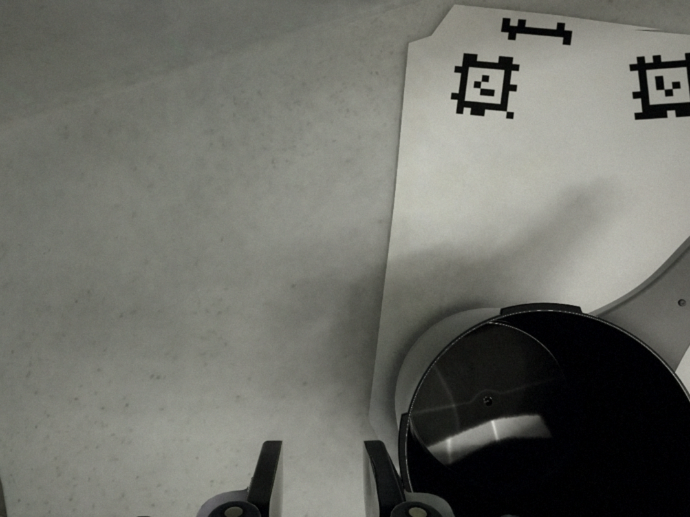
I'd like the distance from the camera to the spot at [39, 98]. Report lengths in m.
0.249 meters.

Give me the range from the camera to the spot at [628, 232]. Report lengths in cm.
24.0 centimeters.

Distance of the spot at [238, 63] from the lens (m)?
0.258 meters.

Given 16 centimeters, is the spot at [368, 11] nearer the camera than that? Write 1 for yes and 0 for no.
0

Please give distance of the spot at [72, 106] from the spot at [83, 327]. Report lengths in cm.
15.3 centimeters.

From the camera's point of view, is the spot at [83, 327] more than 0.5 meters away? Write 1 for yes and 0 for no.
0

